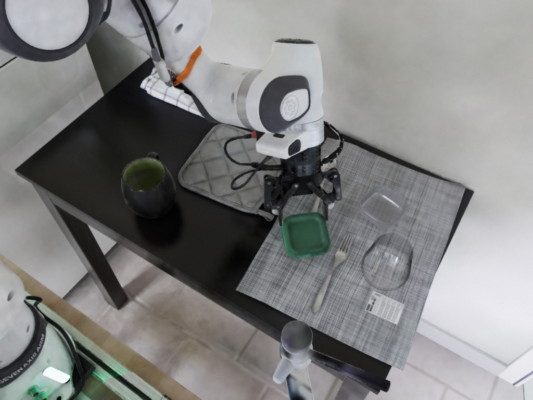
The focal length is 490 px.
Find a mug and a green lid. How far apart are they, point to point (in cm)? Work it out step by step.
Mug: pixel (145, 200), depth ≈ 94.9 cm
Green lid: pixel (311, 240), depth ≈ 93.3 cm
Difference in the image plane ≈ 33.1 cm
Depth difference = 94.9 - 93.3 = 1.6 cm
Distance = √(difference in the image plane² + depth difference²) = √(33.1² + 1.6²) = 33.1 cm
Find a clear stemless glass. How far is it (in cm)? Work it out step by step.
Position in the image: (384, 254)
Edge pixels: (382, 290), (391, 232)
Size in pixels = √((391 - 382)² + (290 - 232)²) = 59 px
Actual size ≈ 10.8 cm
Distance from the camera = focal length × actual size / size in pixels = 490 × 10.8 / 59 = 89.7 cm
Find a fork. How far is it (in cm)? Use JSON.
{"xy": [341, 257], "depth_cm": 96.8}
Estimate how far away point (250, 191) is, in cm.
105.4
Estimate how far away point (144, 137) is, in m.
1.161
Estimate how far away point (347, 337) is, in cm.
87.6
